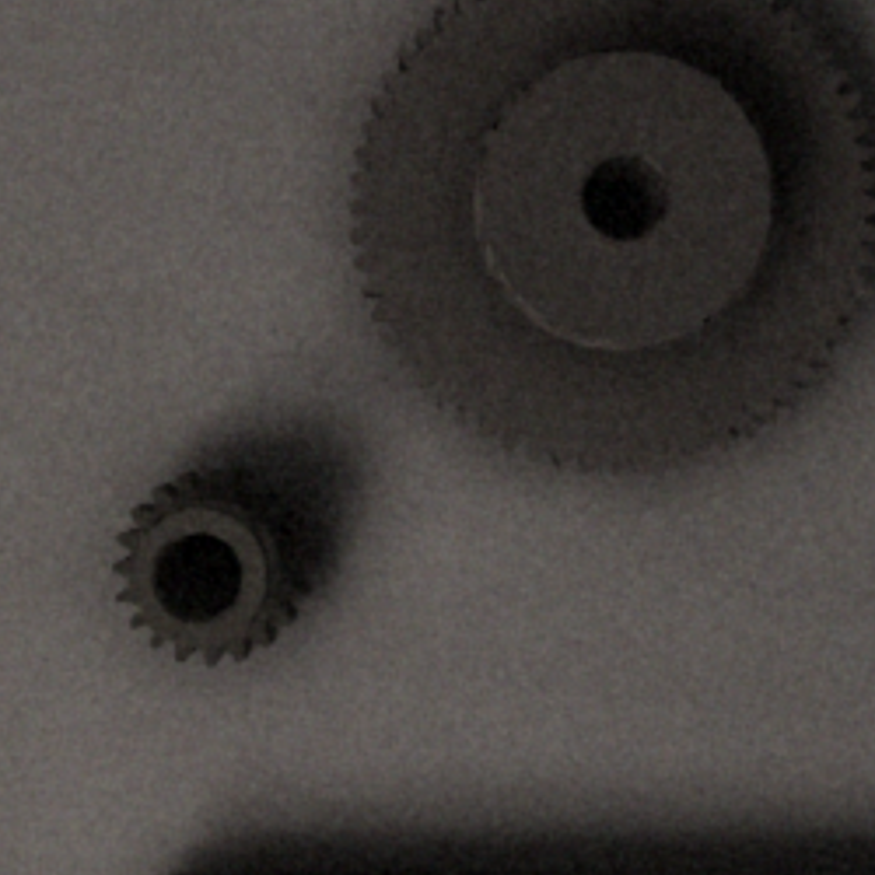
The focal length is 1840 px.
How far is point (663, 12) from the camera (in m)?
0.22
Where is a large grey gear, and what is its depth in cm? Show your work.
Pixel: (726, 183)
Opposite edges: (357, 174), (874, 239)
Apparent size = sqrt((874 - 357)**2 + (239 - 174)**2) = 521 px
True size ~ 6.1 cm
Depth = focal length * true size / apparent size = 1840 * 6.1 / 521 = 21.5 cm
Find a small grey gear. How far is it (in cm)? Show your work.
Pixel: (152, 579)
Opposite edges: (152, 504), (276, 627)
Apparent size = sqrt((276 - 152)**2 + (627 - 504)**2) = 175 px
True size ~ 2.1 cm
Depth = focal length * true size / apparent size = 1840 * 2.1 / 175 = 22.1 cm
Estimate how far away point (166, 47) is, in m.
0.23
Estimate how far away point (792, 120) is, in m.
0.21
